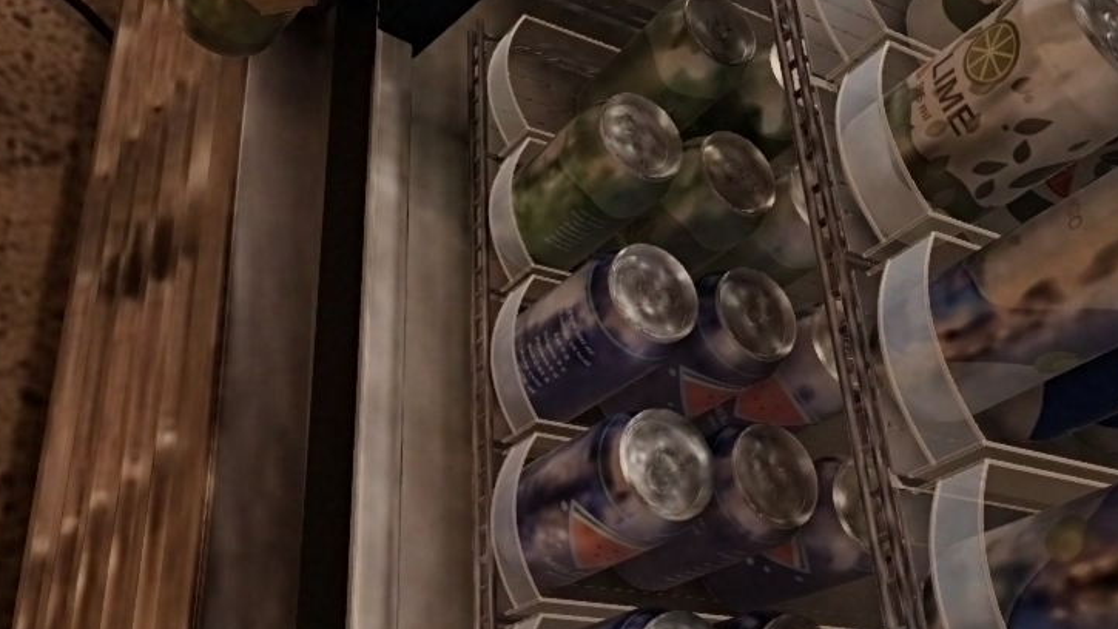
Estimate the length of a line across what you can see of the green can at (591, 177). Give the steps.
Actual span: about 6.4 cm
Edge pixels: (556, 132), (627, 223)
Span in the image = sqrt((627 - 556)^2 + (223 - 132)^2) = 115 px
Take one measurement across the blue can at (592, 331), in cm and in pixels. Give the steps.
Actual span: about 10.7 cm
Edge pixels: (519, 376), (687, 274)
Span in the image = sqrt((687 - 519)^2 + (376 - 274)^2) = 197 px
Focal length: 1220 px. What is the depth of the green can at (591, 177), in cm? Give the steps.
Distance = focal length * actual span / span in the image = 1220 * 6.4 / 115 = 67.9 cm
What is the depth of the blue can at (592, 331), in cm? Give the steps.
Distance = focal length * actual span / span in the image = 1220 * 10.7 / 197 = 66.3 cm
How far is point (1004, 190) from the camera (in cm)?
47.6
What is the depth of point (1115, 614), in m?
0.365
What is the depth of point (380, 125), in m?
0.775
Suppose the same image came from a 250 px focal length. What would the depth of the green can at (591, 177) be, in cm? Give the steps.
Distance = focal length * actual span / span in the image = 250 * 6.4 / 115 = 13.9 cm
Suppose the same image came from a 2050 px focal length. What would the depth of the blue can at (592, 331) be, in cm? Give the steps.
Distance = focal length * actual span / span in the image = 2050 * 10.7 / 197 = 111.3 cm
